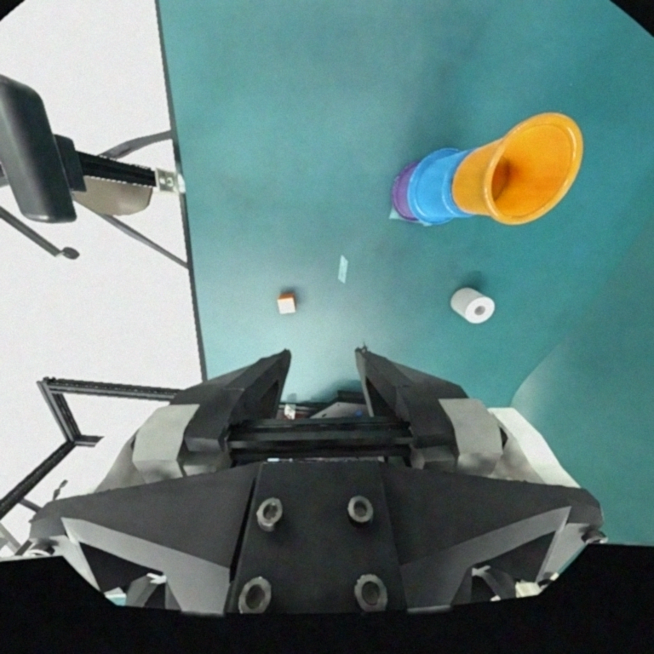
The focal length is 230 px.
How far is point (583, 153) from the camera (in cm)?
31.9
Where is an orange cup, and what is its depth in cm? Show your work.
Pixel: (489, 183)
Edge pixels: (501, 138), (545, 212)
Size in pixels = sqrt((545 - 501)^2 + (212 - 138)^2) = 86 px
True size: about 6.0 cm
Depth = focal length * true size / size in pixels = 230 * 6.0 / 86 = 16.0 cm
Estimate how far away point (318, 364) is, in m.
0.468
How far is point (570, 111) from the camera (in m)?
0.298
